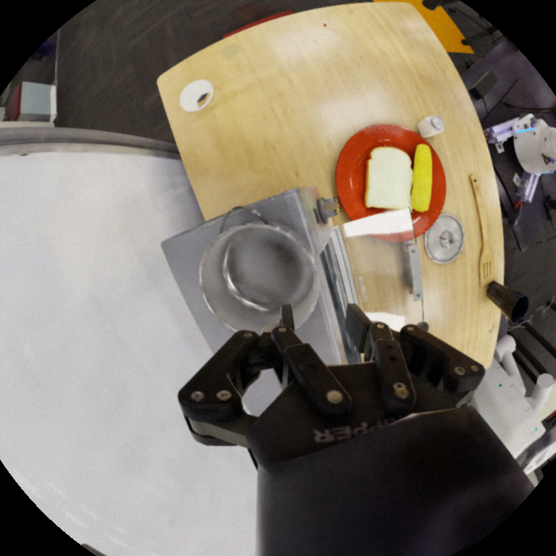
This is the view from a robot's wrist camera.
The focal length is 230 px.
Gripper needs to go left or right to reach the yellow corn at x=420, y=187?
Right.

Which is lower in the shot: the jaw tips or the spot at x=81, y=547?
The spot at x=81, y=547.

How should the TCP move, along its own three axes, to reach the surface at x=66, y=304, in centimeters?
31.4 centimeters to the left, 2.0 centimeters down, 4.1 centimeters forward.

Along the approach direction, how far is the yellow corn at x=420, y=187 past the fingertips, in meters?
0.255 meters.

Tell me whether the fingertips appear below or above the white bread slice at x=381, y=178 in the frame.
Below.

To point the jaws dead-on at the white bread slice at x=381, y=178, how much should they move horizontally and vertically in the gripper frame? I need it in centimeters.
18.3 centimeters to the right, 15.2 centimeters up.

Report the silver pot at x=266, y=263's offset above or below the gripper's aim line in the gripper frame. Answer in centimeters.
1.4 centimeters up.

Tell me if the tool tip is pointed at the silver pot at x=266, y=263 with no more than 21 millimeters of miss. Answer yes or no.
No.

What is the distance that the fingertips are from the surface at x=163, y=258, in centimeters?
38.0 centimeters.

